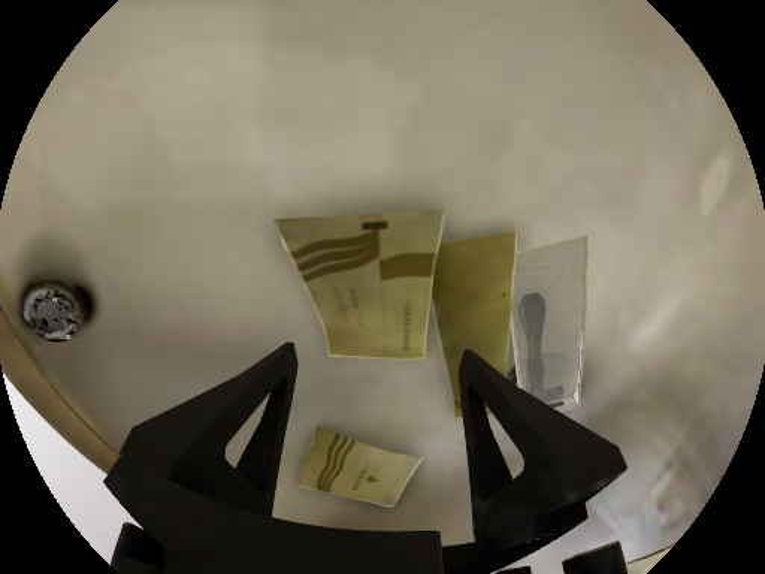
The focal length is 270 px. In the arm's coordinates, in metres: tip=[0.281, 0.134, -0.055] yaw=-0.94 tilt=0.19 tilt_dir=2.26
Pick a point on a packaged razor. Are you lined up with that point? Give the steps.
Packaged razor: at (555, 308)
Spot straight below the gripper: (391, 318)
Offset right in the image ≈ 0.087 m
Offset up in the image ≈ 0.014 m
Image right, in the arm's axes = (cos(yaw), sin(yaw)) = (cos(-0.94), sin(-0.94)) = (0.590, -0.808)
Image up, in the arm's axes = (-sin(yaw), cos(yaw)) = (0.808, 0.590)
Move = offset right · image right + offset up · image up = 0.087 · (0.590, -0.808) + 0.014 · (0.808, 0.590) = (0.063, -0.062) m
Goal = tip + move = (0.281, 0.134) + (0.063, -0.062) = (0.344, 0.072) m
Length of the move = √(0.063² + (-0.062)²) = 0.088 m
Lined up (within 0.02 m)? 0.088 ≥ 0.02, so no
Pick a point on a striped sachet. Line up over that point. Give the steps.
Striped sachet: at (389, 254)
Spot straight below the gripper: (391, 318)
Offset right in the image ≈ -0.002 m
Offset up in the image ≈ 0.038 m
Image right, in the arm's axes = (cos(yaw), sin(yaw)) = (cos(-0.94), sin(-0.94)) = (0.590, -0.808)
Image up, in the arm's axes = (-sin(yaw), cos(yaw)) = (0.808, 0.590)
Move = offset right · image right + offset up · image up = -0.002 · (0.590, -0.808) + 0.038 · (0.808, 0.590) = (0.030, 0.024) m
Goal = tip + move = (0.281, 0.134) + (0.030, 0.024) = (0.311, 0.158) m
Length of the move = √(0.030² + 0.024²) = 0.038 m
Lined up to begin with (within 0.02 m)? 0.038 ≥ 0.02, so no
